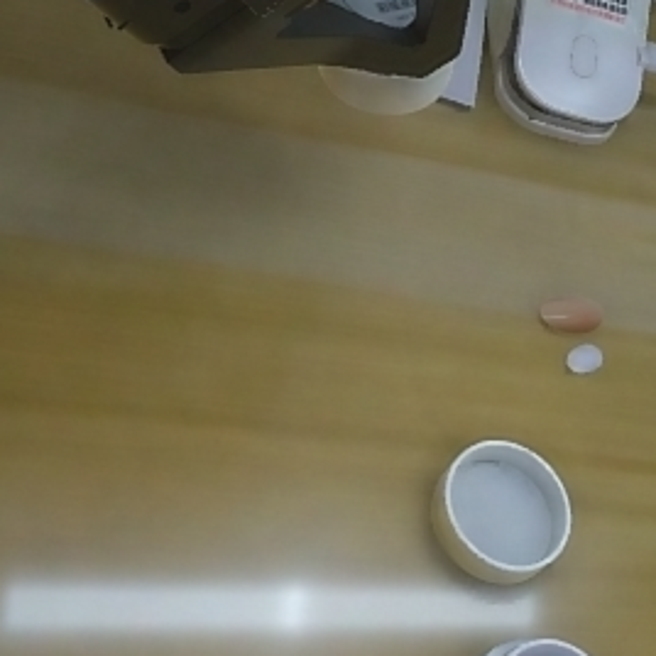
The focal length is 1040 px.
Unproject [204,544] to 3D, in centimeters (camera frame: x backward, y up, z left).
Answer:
(-23.6, -4.7, 2.6)

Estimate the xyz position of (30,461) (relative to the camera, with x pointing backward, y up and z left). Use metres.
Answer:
(-0.235, -0.028, 0.062)

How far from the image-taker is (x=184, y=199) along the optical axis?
284 mm

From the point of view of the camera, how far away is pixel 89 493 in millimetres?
235

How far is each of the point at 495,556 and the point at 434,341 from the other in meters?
0.062

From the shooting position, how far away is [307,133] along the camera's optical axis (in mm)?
309

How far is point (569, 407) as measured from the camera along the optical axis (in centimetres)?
28.3

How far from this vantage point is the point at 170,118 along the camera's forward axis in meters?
0.297

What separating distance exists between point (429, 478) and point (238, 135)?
113 millimetres

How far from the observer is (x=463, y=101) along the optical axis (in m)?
0.330

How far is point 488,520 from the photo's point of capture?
0.833 feet

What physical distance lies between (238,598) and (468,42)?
0.649 feet

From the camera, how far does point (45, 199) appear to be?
10.68 inches

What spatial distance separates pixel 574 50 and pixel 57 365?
0.630 ft
